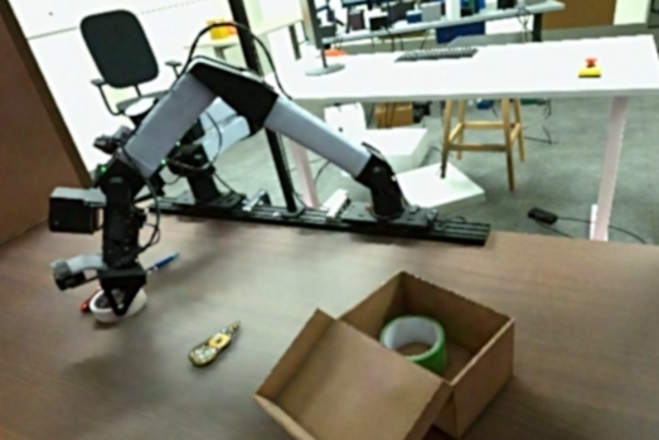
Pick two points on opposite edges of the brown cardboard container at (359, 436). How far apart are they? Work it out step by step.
Physical size ≈ 23.6 cm
Edge pixels: (317, 308), (464, 430)
Apparent size = sqrt((464 - 317)^2 + (430 - 308)^2) = 191 px
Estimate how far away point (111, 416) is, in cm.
66.0
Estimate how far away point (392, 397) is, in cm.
51.7
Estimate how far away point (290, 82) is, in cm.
205.2
